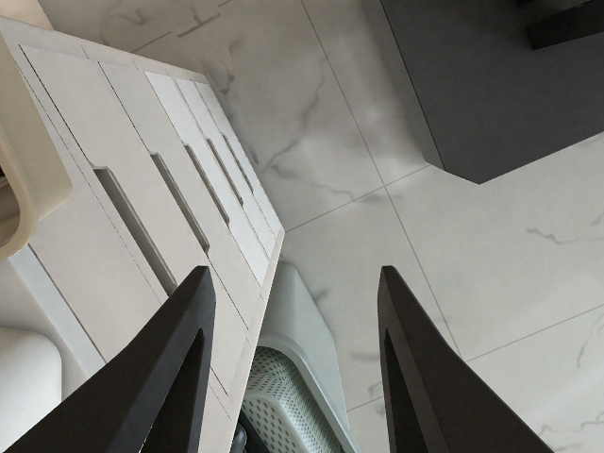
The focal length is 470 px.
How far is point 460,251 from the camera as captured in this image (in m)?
1.370

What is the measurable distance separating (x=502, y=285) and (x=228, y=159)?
889mm

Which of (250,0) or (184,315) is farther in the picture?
(250,0)

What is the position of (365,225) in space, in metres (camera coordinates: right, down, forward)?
(0.185, -0.004, 1.359)

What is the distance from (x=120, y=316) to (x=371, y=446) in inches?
53.19

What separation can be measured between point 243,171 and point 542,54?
2.386 feet

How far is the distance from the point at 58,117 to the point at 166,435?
44.1cm

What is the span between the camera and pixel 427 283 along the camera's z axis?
1397 mm

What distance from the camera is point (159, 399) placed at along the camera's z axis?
8.5 centimetres

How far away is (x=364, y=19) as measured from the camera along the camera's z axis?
1225mm

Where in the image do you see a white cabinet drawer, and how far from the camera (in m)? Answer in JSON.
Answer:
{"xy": [166, 87], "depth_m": 0.861}

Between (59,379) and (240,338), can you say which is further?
(240,338)

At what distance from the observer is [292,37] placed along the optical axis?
4.074 feet

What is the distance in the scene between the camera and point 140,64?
30.70 inches

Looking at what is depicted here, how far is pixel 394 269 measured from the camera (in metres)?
0.113

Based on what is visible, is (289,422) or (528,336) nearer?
(289,422)

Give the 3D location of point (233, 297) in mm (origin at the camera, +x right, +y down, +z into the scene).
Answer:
(-101, 105, 703)

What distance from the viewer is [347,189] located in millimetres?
1335
